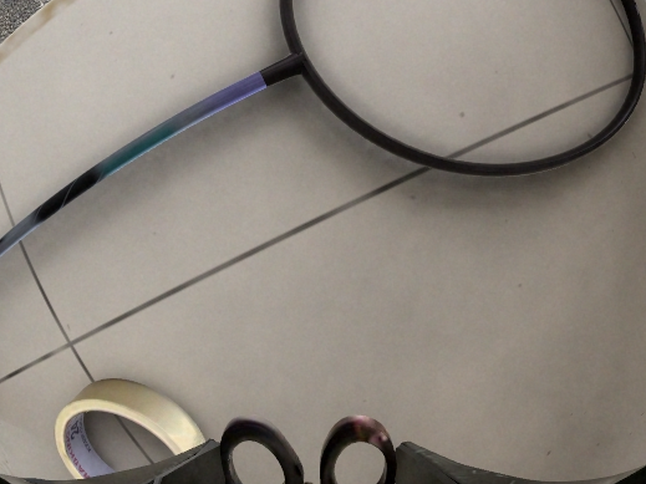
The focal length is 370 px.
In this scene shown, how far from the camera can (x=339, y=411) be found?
0.601 feet

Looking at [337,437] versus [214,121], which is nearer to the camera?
[337,437]

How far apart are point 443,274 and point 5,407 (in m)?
0.301

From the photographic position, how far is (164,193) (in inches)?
6.42

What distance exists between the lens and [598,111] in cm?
16.8

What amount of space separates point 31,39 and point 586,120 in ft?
1.066

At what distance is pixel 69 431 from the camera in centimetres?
15.8

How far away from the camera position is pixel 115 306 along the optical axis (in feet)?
0.555

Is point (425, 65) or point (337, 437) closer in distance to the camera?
point (337, 437)

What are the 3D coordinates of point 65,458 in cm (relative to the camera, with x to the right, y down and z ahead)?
(-15.1, 12.8, 15.4)

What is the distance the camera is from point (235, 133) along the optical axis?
161 millimetres

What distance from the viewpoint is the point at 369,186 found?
16.8 centimetres

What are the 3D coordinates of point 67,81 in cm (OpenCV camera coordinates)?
(-13.5, -8.6, 15.1)

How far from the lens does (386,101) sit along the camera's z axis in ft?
0.534

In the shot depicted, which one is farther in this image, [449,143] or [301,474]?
[449,143]

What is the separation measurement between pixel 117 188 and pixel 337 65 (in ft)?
0.398

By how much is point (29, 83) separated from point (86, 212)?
88 millimetres
